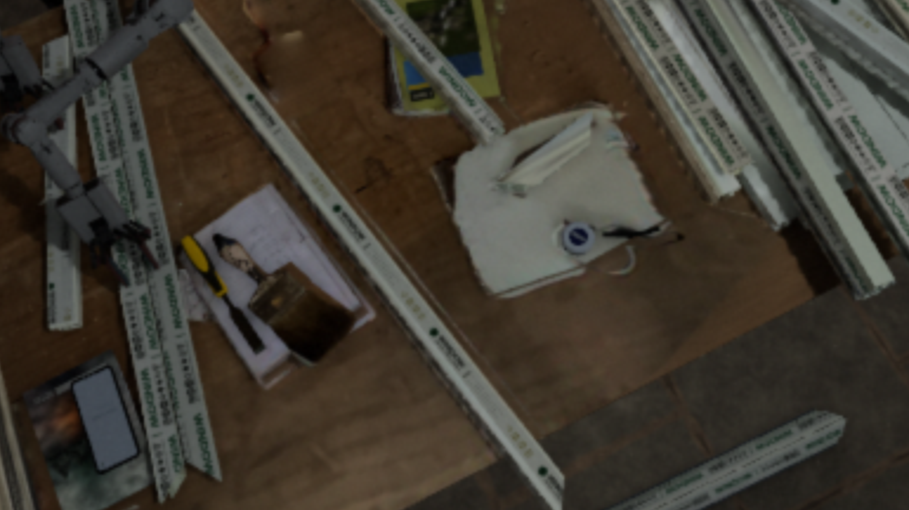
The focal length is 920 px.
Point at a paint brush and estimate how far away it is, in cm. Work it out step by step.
Position in the image: (324, 322)
Edges: (224, 236), (335, 347)
Size in the image = sqrt((335 - 224)^2 + (347 - 236)^2) = 157 px
True size ≈ 30.3 cm
Distance = focal length * true size / size in the image = 920 * 30.3 / 157 = 177.6 cm
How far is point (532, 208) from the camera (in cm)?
173.0
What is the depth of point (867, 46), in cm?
162.5
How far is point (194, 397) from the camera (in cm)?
162.8
